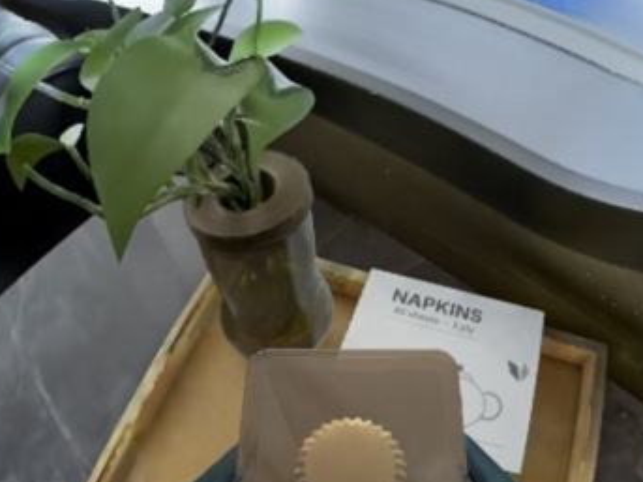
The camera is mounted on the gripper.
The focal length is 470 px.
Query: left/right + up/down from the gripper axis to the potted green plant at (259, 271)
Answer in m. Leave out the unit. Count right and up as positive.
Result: -0.047, -0.011
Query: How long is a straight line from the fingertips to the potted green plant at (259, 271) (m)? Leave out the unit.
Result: 0.141
